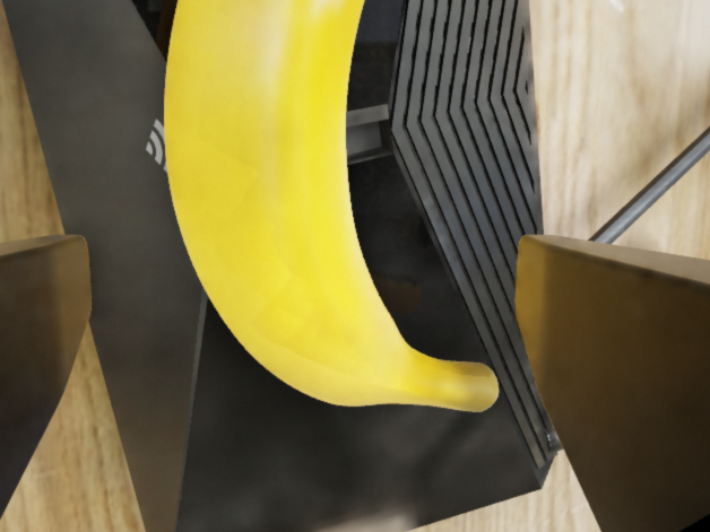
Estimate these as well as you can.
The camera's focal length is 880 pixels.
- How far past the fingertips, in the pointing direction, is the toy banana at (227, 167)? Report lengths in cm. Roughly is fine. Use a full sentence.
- Looking down the gripper's axis, the fingertips are behind the toy banana by 6cm.
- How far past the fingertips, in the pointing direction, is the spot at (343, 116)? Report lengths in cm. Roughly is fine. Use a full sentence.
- Looking down the gripper's axis, the fingertips are behind the spot at (343, 116) by 7cm.
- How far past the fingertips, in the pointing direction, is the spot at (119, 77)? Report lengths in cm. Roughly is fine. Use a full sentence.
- Looking down the gripper's axis, the fingertips are behind the spot at (119, 77) by 10cm.
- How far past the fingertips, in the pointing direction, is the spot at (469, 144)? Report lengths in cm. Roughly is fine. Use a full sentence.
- Looking down the gripper's axis, the fingertips are behind the spot at (469, 144) by 12cm.
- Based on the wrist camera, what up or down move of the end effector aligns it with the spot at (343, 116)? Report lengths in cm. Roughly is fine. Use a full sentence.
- From the hand camera's perspective, the spot at (343, 116) is offset from the gripper centerline by 1cm up.
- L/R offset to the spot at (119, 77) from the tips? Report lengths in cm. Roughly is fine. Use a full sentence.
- The side-to-side move that centers the gripper on the spot at (119, 77) is 4cm left.
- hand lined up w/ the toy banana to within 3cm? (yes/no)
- yes
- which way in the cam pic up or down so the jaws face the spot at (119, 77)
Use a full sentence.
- Judging by the wrist camera, the tool tip reaches alignment with the spot at (119, 77) by moving up.
